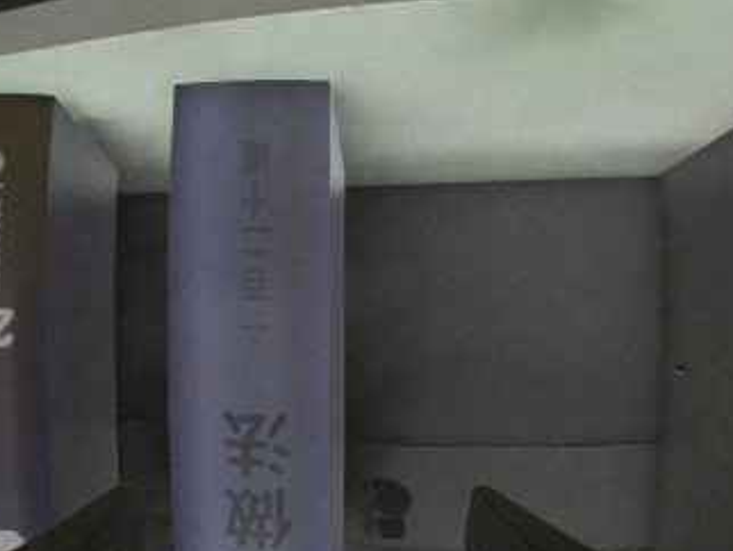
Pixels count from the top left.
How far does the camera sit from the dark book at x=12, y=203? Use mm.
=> 177 mm from the camera.
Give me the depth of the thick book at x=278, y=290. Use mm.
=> Depth: 175 mm.
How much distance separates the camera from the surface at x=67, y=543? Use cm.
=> About 7.8 cm from the camera.
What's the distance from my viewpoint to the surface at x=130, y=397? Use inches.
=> Roughly 17.5 in.
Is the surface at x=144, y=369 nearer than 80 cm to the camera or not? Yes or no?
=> yes
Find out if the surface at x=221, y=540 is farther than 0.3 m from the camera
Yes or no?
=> no
